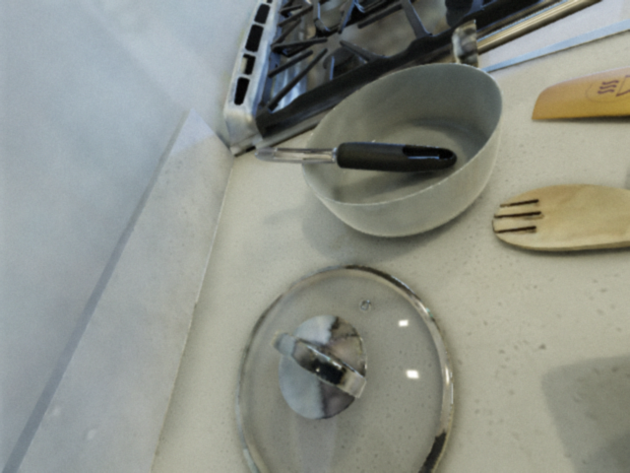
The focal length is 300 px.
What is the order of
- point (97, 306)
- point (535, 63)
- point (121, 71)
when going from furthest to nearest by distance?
point (121, 71) > point (535, 63) > point (97, 306)

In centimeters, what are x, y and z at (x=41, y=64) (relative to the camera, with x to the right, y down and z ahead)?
(-26.3, -16.5, 29.2)

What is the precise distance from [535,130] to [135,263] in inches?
15.90

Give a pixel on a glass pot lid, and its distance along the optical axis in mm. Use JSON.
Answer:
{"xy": [335, 332], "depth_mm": 228}

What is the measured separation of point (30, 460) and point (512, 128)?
463 mm

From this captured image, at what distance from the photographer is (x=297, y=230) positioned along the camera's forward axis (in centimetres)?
35.1

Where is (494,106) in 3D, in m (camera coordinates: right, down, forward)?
(0.148, -0.106, 0.249)

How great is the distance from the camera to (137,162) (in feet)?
1.19

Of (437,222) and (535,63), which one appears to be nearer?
(437,222)

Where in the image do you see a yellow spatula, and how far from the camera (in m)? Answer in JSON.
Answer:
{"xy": [600, 86], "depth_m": 0.264}

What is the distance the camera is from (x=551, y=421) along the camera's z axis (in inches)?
6.68

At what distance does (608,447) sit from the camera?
0.15 metres

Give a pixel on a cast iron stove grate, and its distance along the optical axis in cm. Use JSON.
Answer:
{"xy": [416, 45], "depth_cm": 37.8}

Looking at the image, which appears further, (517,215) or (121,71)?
(121,71)

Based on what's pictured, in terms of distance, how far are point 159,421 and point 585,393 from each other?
12.95 inches

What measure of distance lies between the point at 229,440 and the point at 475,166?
0.29 meters

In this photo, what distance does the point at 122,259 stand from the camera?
0.962 ft

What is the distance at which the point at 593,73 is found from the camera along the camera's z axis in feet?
0.94

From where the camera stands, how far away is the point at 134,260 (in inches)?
11.97

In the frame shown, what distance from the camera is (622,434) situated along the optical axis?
15.5cm

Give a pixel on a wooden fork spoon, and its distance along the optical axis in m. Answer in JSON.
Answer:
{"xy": [608, 215], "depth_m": 0.206}
